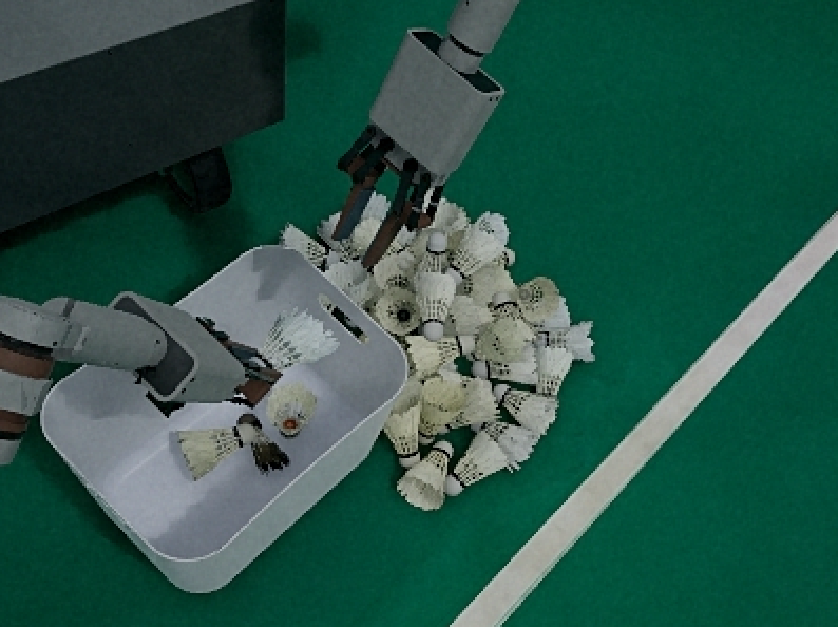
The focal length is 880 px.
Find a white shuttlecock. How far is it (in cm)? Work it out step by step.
Position in the image: (305, 336)
Opposite edges: (282, 371), (316, 319)
Apparent size = √((316 - 282)² + (371 - 319)²) = 62 px
Physical size ≈ 5.9 cm
Distance from the camera = focal length · physical size / apparent size = 880 · 5.9 / 62 = 83.7 cm
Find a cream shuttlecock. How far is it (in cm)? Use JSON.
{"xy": [429, 362], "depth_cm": 110.6}
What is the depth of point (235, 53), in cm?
92.3
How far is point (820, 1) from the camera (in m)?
1.743
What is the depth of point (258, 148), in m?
1.291
